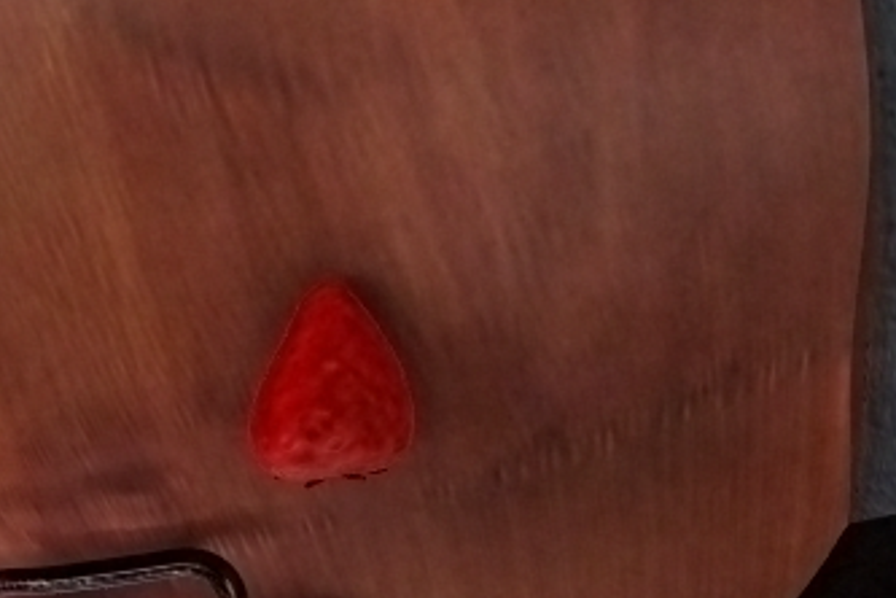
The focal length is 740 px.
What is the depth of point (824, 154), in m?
0.190
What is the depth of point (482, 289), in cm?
19.4
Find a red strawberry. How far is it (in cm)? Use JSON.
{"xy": [343, 378], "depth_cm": 16.3}
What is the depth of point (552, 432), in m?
0.207
